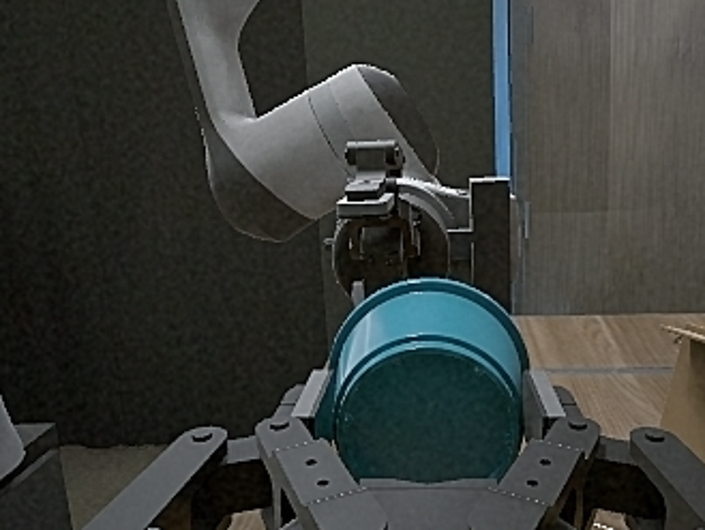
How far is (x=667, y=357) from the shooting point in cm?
73.9

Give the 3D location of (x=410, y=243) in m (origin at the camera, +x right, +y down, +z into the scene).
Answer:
(0.037, -0.013, 0.336)

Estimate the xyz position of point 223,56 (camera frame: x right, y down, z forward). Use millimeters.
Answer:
(-101, -177, 526)

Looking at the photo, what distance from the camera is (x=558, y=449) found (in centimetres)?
13.4

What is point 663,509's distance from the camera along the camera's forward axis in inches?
5.64

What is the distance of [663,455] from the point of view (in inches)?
5.40

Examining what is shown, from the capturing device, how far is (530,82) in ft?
6.350

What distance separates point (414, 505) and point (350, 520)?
0.073 feet

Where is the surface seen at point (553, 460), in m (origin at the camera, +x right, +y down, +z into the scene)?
(0.046, 0.043, 0.130)

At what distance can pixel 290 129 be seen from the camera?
1.565 feet

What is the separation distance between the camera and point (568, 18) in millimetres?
1869

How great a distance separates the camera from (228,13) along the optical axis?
538 millimetres

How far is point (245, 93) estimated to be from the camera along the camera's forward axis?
1.789ft

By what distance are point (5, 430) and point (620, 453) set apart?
609 millimetres
